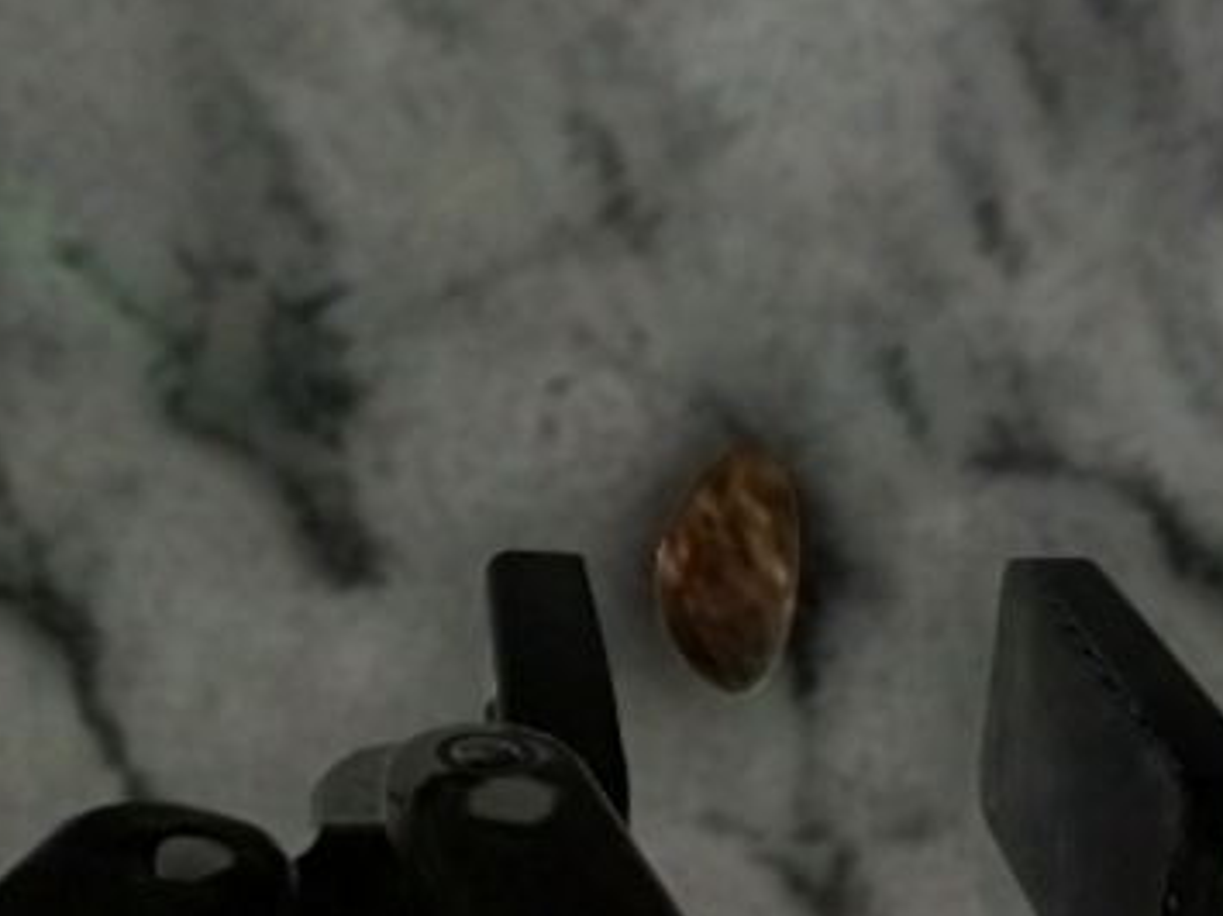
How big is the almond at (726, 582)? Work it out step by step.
Real size ≈ 2.0 cm
Opposite edges: (726, 451), (726, 692)
Size in pixels = 692 - 451 = 241 px
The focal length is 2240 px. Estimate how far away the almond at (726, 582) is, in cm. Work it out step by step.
Distance from the camera = focal length · real size / size in pixels = 2240 · 2.0 / 241 = 18.6 cm
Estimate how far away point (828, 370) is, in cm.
18.4
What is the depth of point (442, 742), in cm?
12.7
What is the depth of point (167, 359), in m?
0.183
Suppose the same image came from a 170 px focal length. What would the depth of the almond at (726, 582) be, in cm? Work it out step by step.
Distance from the camera = focal length · real size / size in pixels = 170 · 2.0 / 241 = 1.4 cm
